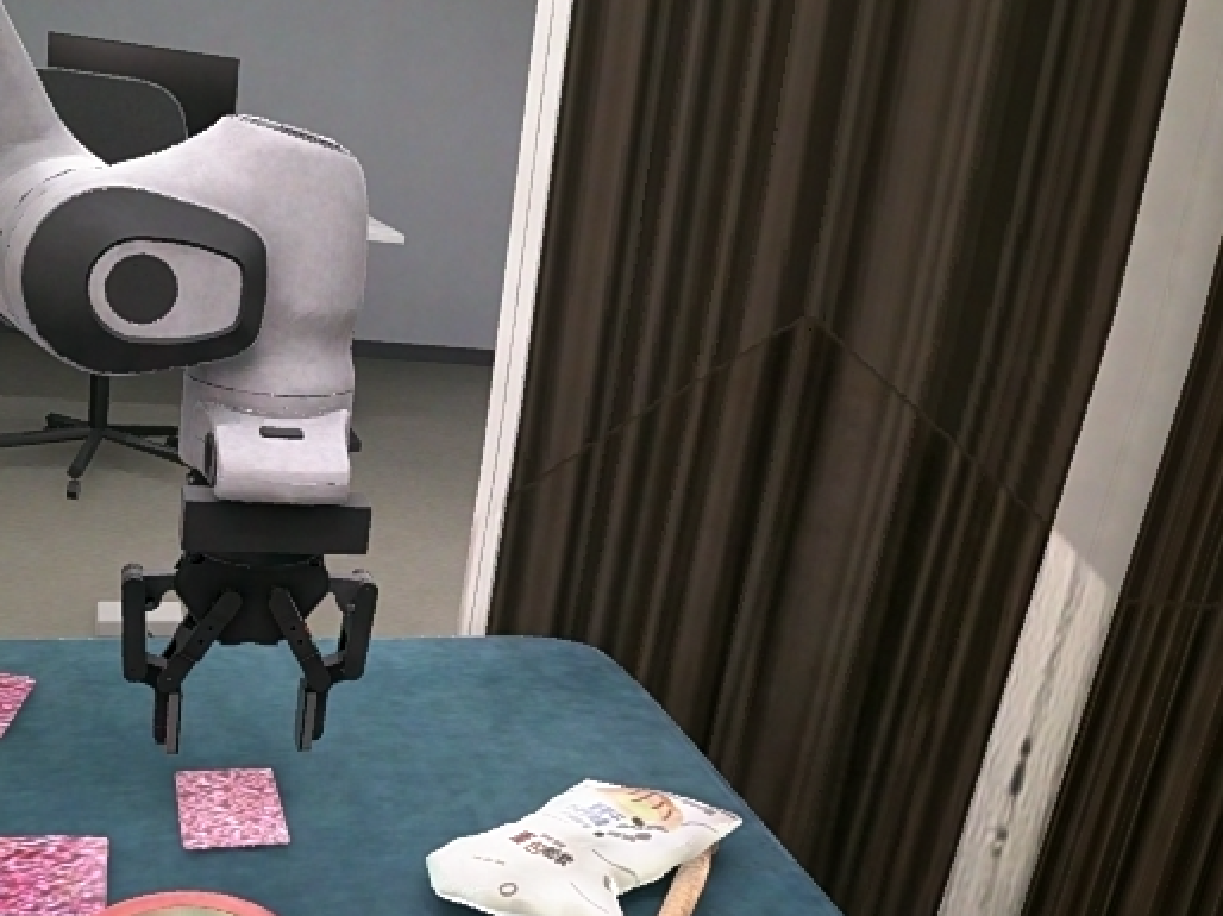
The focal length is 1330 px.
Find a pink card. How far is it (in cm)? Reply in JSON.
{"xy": [251, 812], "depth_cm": 76.0}
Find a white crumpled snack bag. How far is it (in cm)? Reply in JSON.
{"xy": [641, 841], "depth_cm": 72.8}
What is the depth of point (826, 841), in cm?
112.6
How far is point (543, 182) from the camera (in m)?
1.046
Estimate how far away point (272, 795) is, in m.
0.781
